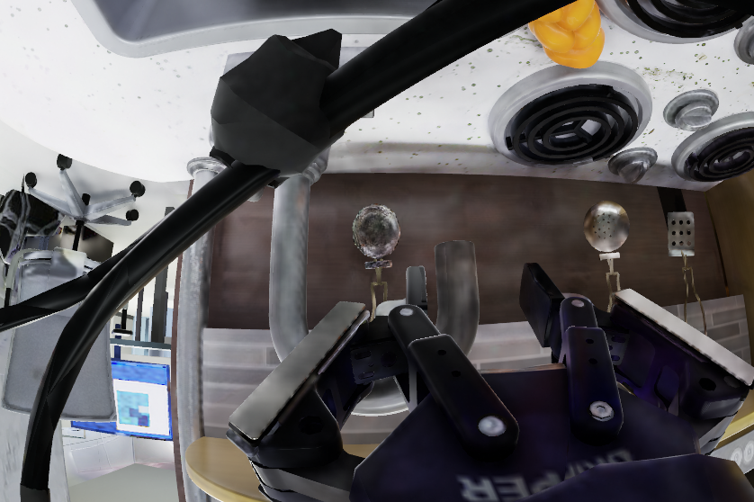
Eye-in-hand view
how far is the hanging utensil at pixel (372, 222) off the gripper centerline, left or right in mm? Tell me briefly.
=> 55 mm to the left, approximately.
What lateral offset do the fingertips have to make up to be aligned with pixel (744, 352) in mm? Tell me briefly.
=> Best guess: 365 mm to the right.
How far from the tips of my gripper is the hanging spatula in mm? Tell me briefly.
=> 263 mm away.
sideways move needed to align with pixel (108, 49) in mm? Answer in a sentence.
=> It comes to 210 mm to the left.
